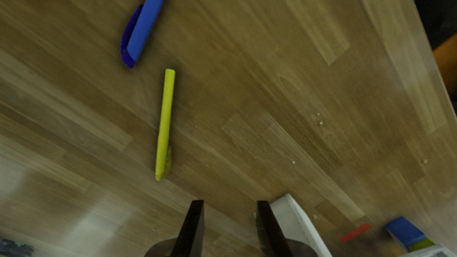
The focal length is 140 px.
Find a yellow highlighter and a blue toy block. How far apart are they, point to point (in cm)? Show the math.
Yellow highlighter: at (165, 103), depth ~ 15.2 cm
Blue toy block: at (404, 229), depth ~ 24.9 cm
Offset in the image plane ~ 42.5 cm
Depth offset = 24.9 - 15.2 = 9.7 cm
Total distance = sqrt(offset in the image plane**2 + depth offset**2) = sqrt(42.5**2 + 9.7**2) = 43.6 cm
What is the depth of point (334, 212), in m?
0.25
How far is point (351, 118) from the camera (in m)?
0.18
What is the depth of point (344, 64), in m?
0.16
